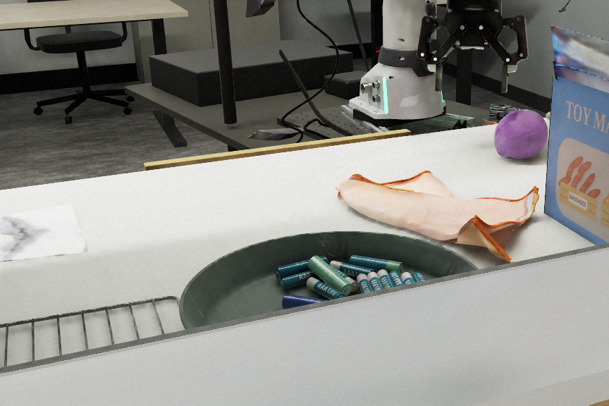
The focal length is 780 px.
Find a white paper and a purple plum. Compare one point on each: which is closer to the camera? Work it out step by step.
White paper: pixel (20, 242), depth ≈ 82.7 cm
Purple plum: pixel (532, 134), depth ≈ 104.4 cm
Compare the depths: 82.7 < 104.4
Answer: white paper
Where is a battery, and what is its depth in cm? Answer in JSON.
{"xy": [346, 289], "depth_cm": 68.8}
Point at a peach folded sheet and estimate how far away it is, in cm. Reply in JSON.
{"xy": [431, 201], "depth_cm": 89.2}
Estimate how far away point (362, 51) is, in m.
1.763
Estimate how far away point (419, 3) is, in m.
1.517
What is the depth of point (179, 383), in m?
0.454
